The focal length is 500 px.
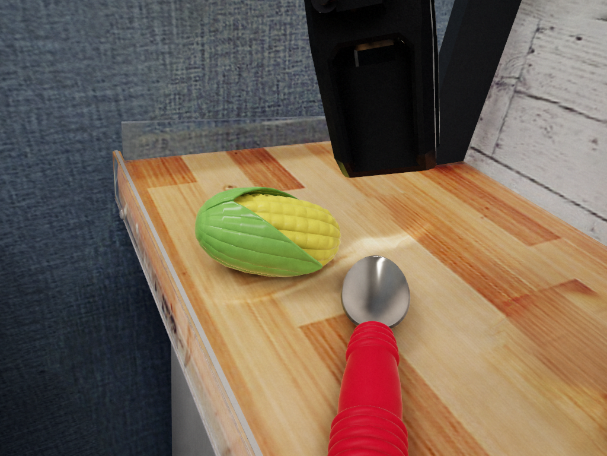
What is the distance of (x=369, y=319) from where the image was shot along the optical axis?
208 millimetres

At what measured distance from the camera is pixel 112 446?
485mm

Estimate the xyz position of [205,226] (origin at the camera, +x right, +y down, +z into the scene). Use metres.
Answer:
(-0.040, -0.001, 0.206)

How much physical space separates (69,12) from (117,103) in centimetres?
5.8

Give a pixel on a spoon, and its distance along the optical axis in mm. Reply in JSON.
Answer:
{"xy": [366, 431], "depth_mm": 139}

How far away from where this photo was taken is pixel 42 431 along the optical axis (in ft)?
1.425

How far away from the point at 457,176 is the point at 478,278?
0.133 meters

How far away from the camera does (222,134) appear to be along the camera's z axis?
36.3 cm

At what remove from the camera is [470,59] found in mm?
338

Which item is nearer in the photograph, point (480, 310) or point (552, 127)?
point (480, 310)

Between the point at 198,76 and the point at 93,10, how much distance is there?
0.241 ft

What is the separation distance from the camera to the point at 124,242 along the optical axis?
0.375 metres

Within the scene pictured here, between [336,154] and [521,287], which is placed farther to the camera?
[521,287]

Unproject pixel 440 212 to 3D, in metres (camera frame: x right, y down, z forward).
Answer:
(0.086, -0.010, 0.313)

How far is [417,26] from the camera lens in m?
0.113

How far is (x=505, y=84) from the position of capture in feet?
1.159

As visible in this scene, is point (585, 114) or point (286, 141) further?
point (286, 141)

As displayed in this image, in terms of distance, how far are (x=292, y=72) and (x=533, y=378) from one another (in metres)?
0.262
